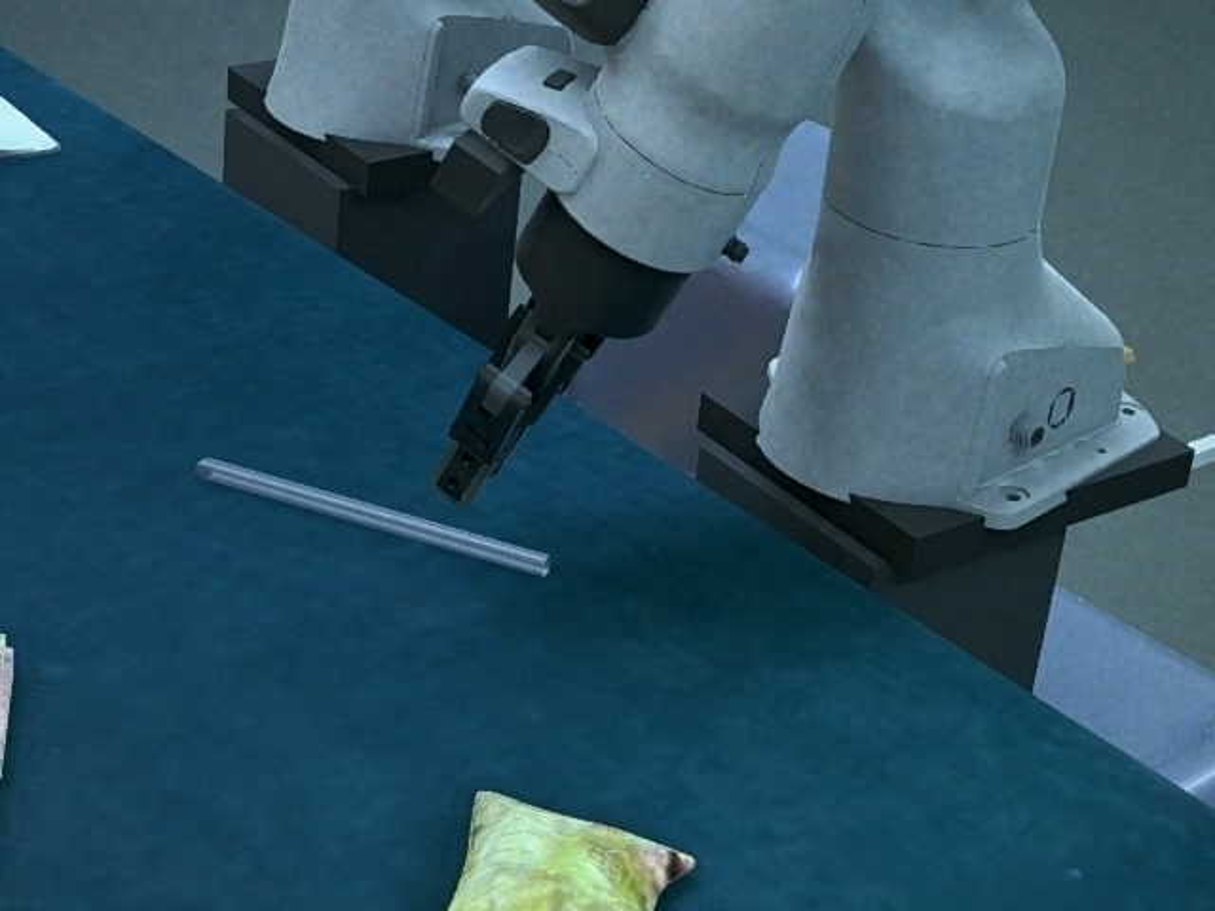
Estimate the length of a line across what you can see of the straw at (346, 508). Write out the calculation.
True span ≈ 18.9 cm
Opposite edges: (196, 465), (550, 567)
Span in pixels = √((550 − 196)² + (567 − 465)²) = 368 px
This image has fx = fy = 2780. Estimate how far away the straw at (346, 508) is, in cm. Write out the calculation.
Distance = focal length × true span / span in pixels = 2780 × 18.9 / 368 = 142.8 cm
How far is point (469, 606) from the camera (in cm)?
130.8
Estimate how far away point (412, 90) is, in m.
1.719
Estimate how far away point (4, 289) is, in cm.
154.7
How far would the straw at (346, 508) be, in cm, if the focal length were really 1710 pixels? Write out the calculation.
Distance = focal length × true span / span in pixels = 1710 × 18.9 / 368 = 87.8 cm
